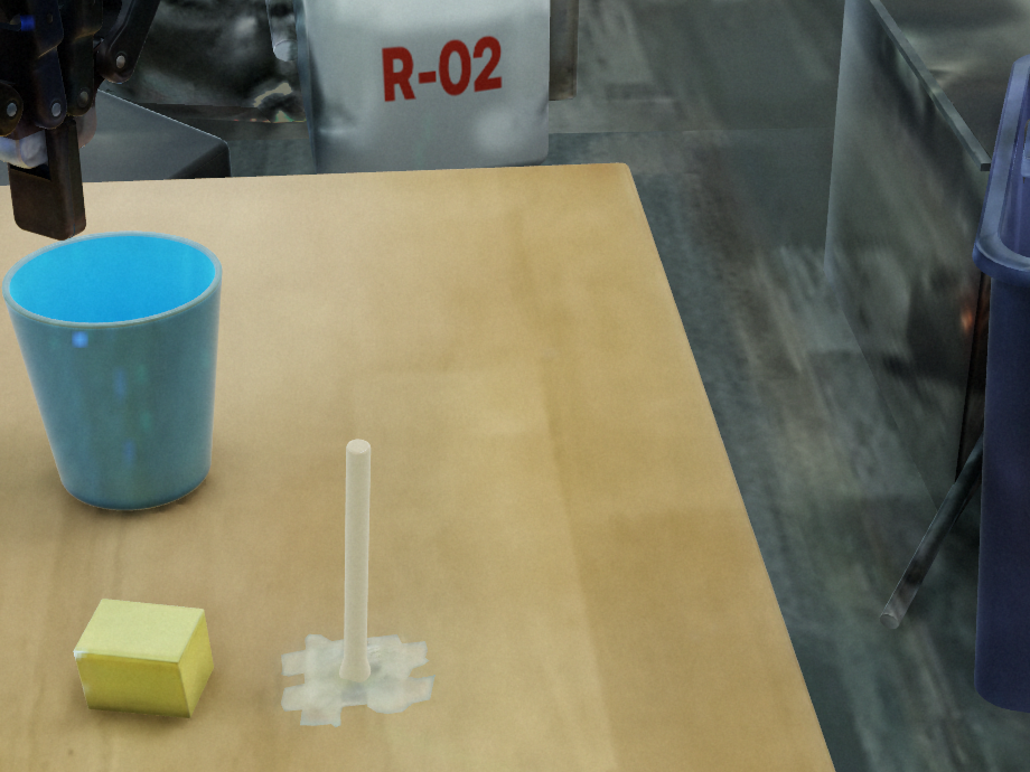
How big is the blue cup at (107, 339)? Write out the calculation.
True size ≈ 10.4 cm
Edge pixels: (98, 507), (114, 231)
Apparent size = sqrt((114 - 98)^2 + (507 - 231)^2) = 276 px
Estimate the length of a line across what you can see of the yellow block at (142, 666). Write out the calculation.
True size ≈ 3.5 cm
Edge pixels: (138, 713), (148, 603)
Apparent size = sqrt((148 - 138)^2 + (713 - 603)^2) = 110 px
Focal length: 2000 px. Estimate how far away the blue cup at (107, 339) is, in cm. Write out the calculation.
Depth = focal length * true size / apparent size = 2000 * 10.4 / 276 = 75.4 cm
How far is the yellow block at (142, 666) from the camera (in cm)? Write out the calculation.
Depth = focal length * true size / apparent size = 2000 * 3.5 / 110 = 63.6 cm
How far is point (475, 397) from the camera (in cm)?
81.2
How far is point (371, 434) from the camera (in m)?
0.786
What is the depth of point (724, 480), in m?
0.758
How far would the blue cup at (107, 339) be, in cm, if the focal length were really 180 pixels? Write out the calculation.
Depth = focal length * true size / apparent size = 180 * 10.4 / 276 = 6.8 cm
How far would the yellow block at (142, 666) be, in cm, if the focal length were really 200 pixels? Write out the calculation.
Depth = focal length * true size / apparent size = 200 * 3.5 / 110 = 6.4 cm
